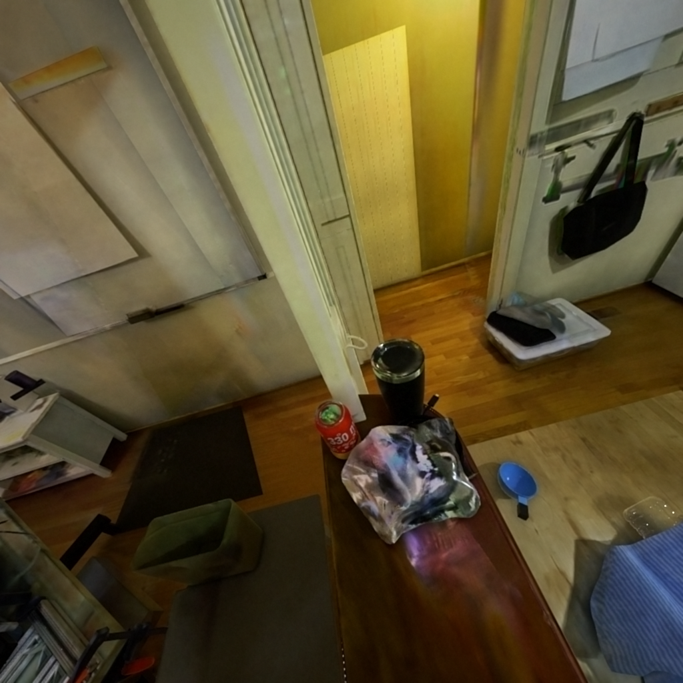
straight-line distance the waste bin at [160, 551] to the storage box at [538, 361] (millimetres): 2058
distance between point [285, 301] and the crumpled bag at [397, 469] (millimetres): 1359
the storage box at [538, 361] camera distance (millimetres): 1660
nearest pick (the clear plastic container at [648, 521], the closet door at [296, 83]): clear plastic container
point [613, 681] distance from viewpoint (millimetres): 372
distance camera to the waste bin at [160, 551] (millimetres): 888
